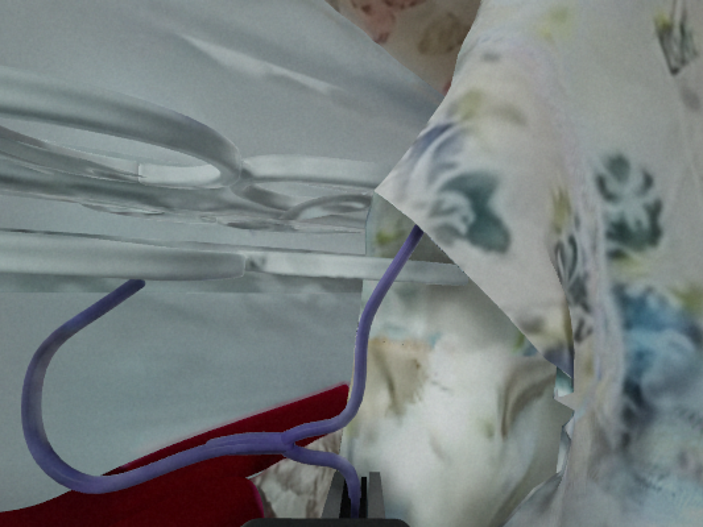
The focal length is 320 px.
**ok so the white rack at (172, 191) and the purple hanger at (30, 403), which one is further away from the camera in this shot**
The white rack.

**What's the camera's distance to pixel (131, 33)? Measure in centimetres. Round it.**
35 cm.

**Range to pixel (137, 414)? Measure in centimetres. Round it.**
40 cm.

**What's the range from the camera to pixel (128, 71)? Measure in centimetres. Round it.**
35 cm.

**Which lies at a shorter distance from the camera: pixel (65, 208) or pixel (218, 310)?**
Pixel (65, 208).

